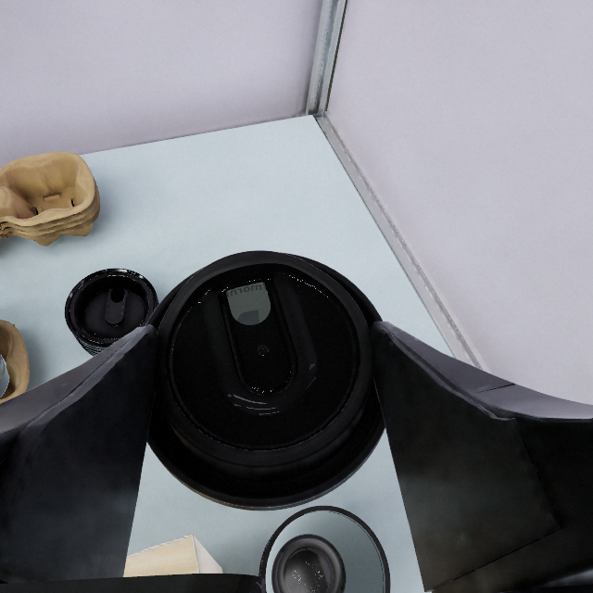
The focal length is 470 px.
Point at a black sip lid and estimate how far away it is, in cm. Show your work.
Location: (240, 429)
Edge pixels: (263, 250), (267, 510)
Size in the image = √((267 - 263)² + (510 - 250)²) = 260 px
True size ≈ 8.1 cm
Distance = focal length · true size / size in the image = 470 · 8.1 / 260 = 14.6 cm
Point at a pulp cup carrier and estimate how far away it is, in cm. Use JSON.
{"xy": [27, 176], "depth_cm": 56.1}
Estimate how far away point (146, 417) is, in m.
0.136
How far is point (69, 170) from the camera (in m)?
0.577
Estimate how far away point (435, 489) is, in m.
0.104
